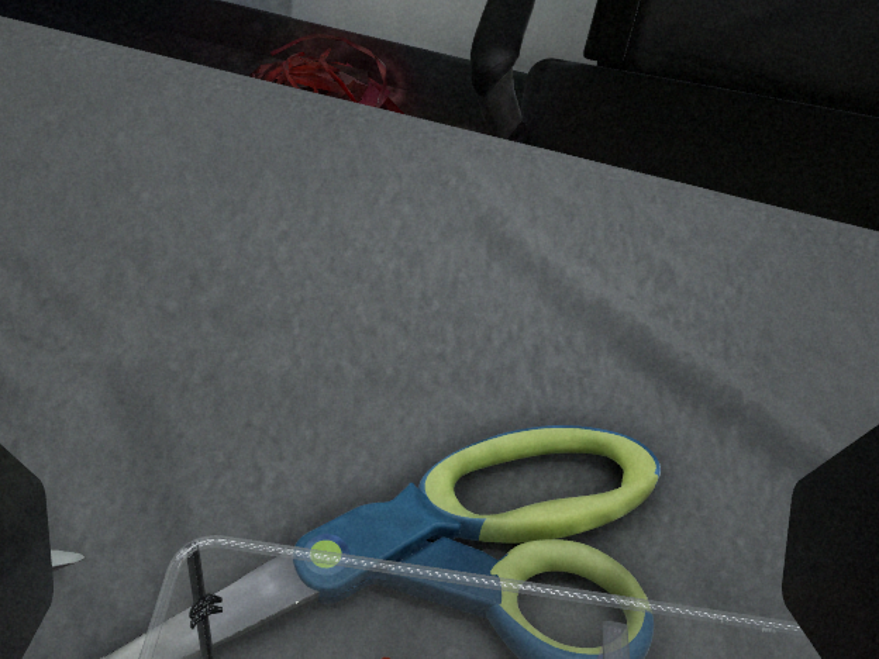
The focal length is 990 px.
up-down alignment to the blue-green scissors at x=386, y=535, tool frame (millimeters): 112 down
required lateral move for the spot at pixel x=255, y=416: left
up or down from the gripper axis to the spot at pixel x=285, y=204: down
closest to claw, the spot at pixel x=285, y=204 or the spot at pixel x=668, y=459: spot at pixel x=668, y=459
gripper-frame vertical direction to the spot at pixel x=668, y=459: down
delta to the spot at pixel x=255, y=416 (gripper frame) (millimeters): 45 left, 92 down, 239 forward
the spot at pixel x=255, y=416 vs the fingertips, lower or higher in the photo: higher
